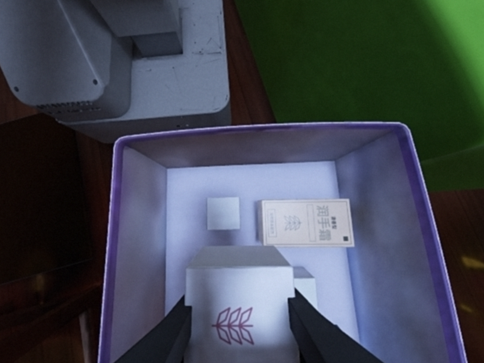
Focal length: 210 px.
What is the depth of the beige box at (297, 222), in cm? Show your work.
Real span ~ 9.9 cm
Opposite edges: (258, 222), (351, 222)
Apparent span = 351 - 258 = 93 px
Depth = focal length * real span / apparent span = 210 * 9.9 / 93 = 22.4 cm
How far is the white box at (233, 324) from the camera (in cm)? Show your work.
Real span ~ 3.4 cm
Opposite edges: (191, 324), (289, 325)
Apparent span = sqrt((289 - 191)**2 + (325 - 324)**2) = 98 px
Depth = focal length * real span / apparent span = 210 * 3.4 / 98 = 7.3 cm
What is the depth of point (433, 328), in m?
0.16
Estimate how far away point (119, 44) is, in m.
0.55
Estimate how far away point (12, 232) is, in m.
0.76
